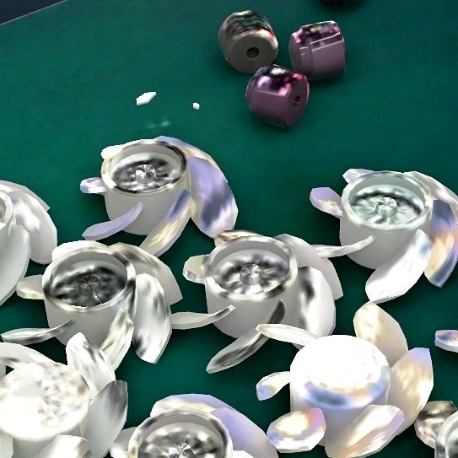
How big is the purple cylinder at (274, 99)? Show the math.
Actual size: about 1.9 cm
Edges: (267, 123), (285, 68)
Size in pixels = sqrt((285 - 267)^2 + (123 - 68)^2) = 58 px
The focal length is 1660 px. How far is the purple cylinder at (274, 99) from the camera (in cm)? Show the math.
Depth = focal length * actual size / size in pixels = 1660 * 1.9 / 58 = 54.4 cm
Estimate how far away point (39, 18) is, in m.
0.612
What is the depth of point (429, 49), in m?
0.584
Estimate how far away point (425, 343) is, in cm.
48.3
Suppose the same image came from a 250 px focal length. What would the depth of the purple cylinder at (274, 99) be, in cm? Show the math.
Depth = focal length * actual size / size in pixels = 250 * 1.9 / 58 = 8.2 cm
